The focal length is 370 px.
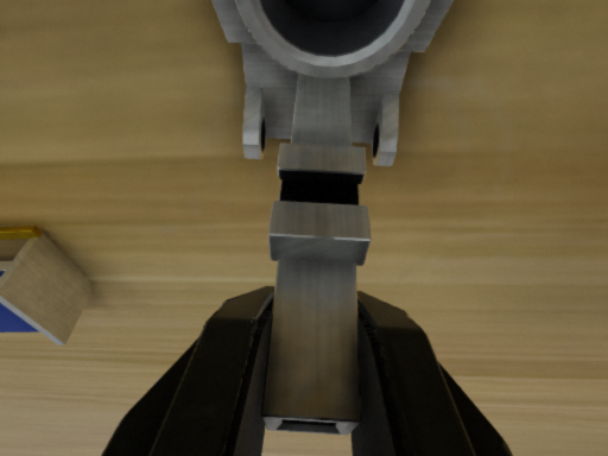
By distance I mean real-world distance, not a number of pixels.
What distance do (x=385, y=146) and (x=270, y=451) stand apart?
564mm

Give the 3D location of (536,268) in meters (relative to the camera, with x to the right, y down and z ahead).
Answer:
(0.123, 0.022, 0.195)

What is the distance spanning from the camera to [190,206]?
0.17 m

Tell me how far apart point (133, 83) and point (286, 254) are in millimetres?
101

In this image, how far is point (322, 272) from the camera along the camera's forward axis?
0.07 metres

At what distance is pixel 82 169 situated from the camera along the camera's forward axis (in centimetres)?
16.0

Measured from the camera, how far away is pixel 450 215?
6.66 inches

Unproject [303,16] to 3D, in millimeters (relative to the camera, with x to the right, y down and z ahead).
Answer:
(0, -54, 94)

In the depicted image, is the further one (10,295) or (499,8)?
(10,295)

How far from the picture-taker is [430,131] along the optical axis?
0.14 m

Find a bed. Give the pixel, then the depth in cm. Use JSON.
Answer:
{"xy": [49, 282], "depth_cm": 19.5}

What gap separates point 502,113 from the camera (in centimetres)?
13.1

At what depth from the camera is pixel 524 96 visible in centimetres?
12.6

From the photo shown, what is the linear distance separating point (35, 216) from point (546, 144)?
0.765 ft

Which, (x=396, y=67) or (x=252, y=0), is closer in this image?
(x=252, y=0)

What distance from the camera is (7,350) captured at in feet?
1.03

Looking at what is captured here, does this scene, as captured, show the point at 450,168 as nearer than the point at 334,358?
No

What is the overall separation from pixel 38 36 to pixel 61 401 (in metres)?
0.44
